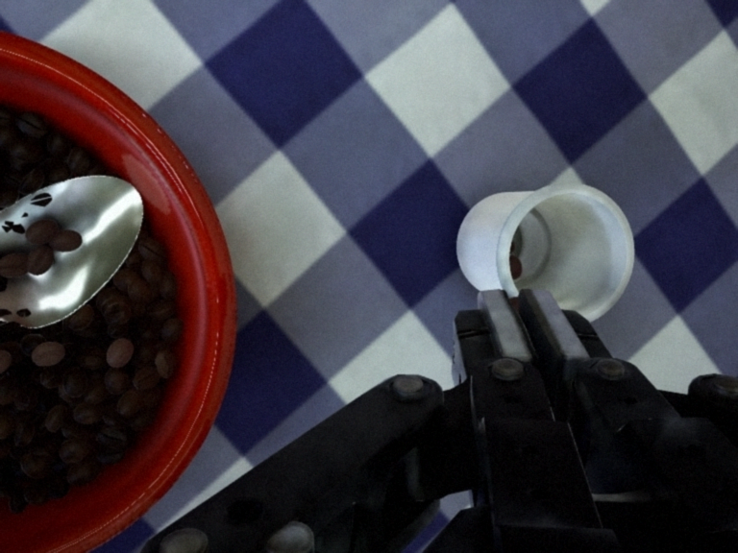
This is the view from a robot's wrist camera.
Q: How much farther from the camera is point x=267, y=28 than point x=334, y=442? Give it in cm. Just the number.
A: 15.4
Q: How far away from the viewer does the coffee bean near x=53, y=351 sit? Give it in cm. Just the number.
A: 22.3
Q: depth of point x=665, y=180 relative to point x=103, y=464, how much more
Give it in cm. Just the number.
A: 5.8
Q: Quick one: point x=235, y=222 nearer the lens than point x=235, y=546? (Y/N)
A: N.
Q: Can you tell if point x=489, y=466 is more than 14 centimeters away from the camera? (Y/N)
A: N.
